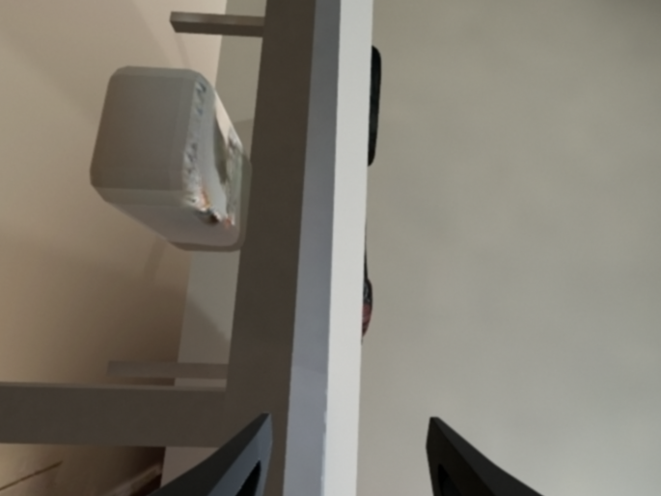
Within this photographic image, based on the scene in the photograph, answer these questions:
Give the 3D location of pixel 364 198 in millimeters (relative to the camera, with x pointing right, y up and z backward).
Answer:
(20, 24, -171)

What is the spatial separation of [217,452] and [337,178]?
5.23 inches

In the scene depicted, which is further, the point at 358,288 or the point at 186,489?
the point at 358,288

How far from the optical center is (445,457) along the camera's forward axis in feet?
0.28

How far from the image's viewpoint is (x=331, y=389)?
6.26 inches

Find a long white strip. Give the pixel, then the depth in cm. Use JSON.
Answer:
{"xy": [349, 233], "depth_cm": 16.9}

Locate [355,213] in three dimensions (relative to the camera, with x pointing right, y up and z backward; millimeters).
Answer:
(15, 16, -170)

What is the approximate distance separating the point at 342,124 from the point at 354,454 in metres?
0.17

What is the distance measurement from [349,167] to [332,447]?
0.14 meters

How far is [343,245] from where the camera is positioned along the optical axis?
0.17 m

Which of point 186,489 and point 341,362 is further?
point 341,362

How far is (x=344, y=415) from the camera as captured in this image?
0.515 feet

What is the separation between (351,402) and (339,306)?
0.05 meters

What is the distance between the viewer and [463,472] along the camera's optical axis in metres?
0.07

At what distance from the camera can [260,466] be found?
0.09m

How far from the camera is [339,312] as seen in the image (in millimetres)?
164

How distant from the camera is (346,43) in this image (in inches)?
7.17
